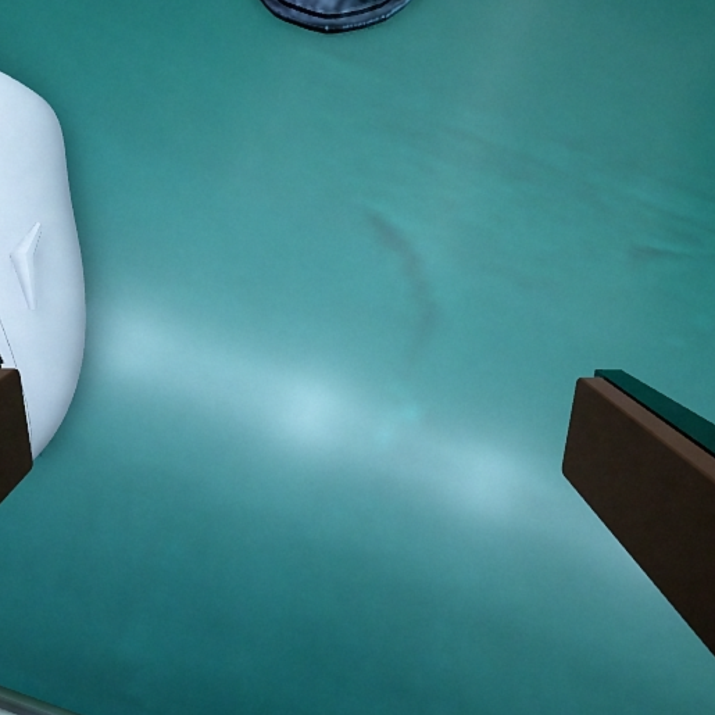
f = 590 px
**Question:** The point at <403, 328> from the point at <300, 606>, distance, in inches? Reply in plain English.
**Answer:** The distance separating the point at <403, 328> and the point at <300, 606> is roughly 3.1 inches.

**Question:** Distance of the point at <142, 296> relative to the point at <70, 707>, in inches? Reply in plain English.
**Answer:** Going straight from the point at <70, 707> to the point at <142, 296> covers 4.1 inches.

**Question:** Checking: how far is the point at <142, 296> from my camera right now, in inches? Reply in plain English.
**Answer:** The distance from the camera to the point at <142, 296> comes out to 6.2 inches.

**Question:** Estimate the distance between the camera and the point at <617, 204>. Measure in inches. Reply in plain English.
**Answer:** The distance from the camera to the point at <617, 204> comes out to 7.0 inches.

**Question:** Please give distance of the point at <192, 369> from the point at <617, 204>. Measure in inches. Reply in plain English.
**Answer:** The distance separating the point at <192, 369> and the point at <617, 204> is roughly 5.1 inches.

